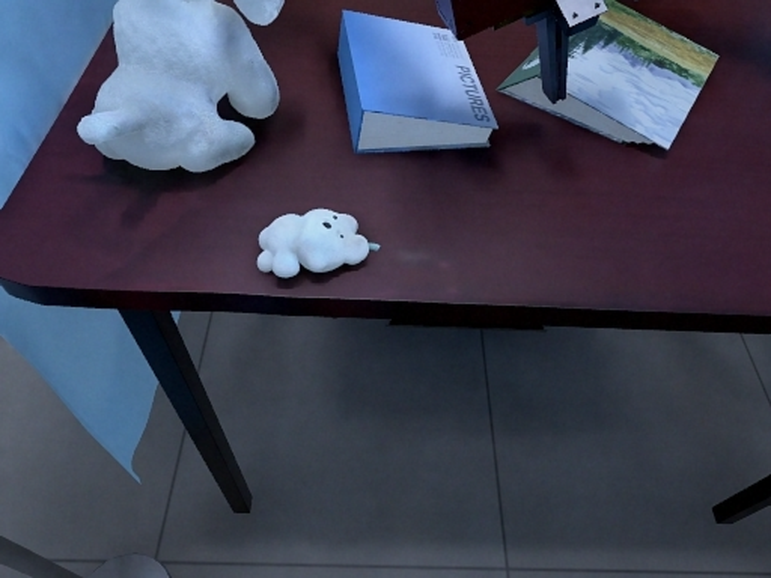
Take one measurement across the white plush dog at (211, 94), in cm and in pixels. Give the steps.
Actual size ≈ 12.6 cm
Opposite edges: (119, 66), (272, 113)
Apparent size = √((272 − 119)² + (113 − 66)²) = 160 px
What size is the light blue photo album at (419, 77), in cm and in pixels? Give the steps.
Actual size ≈ 12.6 cm
Opposite edges: (343, 82), (477, 75)
Apparent size = √((477 − 343)² + (82 − 75)²) = 134 px
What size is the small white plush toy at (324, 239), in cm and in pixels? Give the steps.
Actual size ≈ 7.2 cm
Opposite edges: (262, 248), (361, 235)
Apparent size = √((361 − 262)² + (248 − 235)²) = 100 px
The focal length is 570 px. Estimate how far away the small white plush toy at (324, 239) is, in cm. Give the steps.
Depth = focal length × actual size / apparent size = 570 × 7.2 / 100 = 41.0 cm
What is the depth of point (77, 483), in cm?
103.3
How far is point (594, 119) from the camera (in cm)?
52.4
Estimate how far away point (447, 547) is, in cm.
100.3
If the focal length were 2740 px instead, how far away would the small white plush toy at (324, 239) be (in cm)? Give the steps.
Depth = focal length × actual size / apparent size = 2740 × 7.2 / 100 = 197.3 cm
